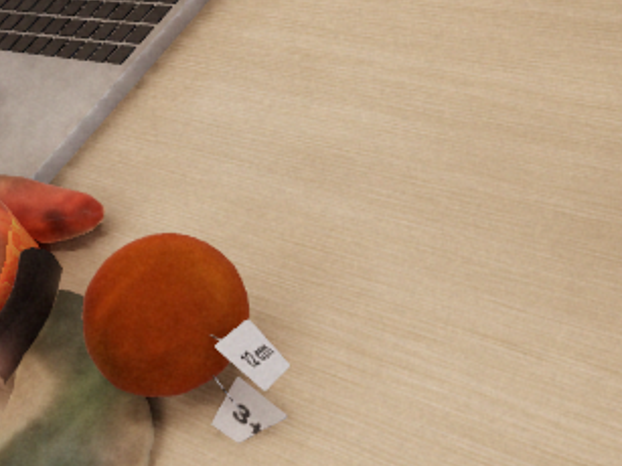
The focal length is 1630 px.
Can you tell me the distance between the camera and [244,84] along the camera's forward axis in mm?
902

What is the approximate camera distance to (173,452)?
715 millimetres

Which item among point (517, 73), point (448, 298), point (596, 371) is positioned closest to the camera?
point (596, 371)

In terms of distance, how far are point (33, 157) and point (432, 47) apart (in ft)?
0.810

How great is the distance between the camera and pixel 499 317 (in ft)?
2.200

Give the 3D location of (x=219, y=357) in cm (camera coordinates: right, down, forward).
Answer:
(-3.9, 5.4, 70.6)

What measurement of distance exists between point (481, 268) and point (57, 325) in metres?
0.222

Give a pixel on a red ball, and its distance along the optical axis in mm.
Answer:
(146, 298), 694 mm

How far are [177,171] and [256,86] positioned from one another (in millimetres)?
66

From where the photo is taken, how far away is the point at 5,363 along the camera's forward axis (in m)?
0.783

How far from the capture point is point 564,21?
2.602 ft

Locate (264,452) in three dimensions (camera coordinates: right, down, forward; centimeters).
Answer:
(-2.0, 9.2, 68.5)

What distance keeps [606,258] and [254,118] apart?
0.269 m

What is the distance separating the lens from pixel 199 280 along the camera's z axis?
700 mm

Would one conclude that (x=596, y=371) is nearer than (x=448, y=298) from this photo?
Yes

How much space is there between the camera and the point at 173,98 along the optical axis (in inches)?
36.62

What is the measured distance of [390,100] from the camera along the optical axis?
82.1 cm
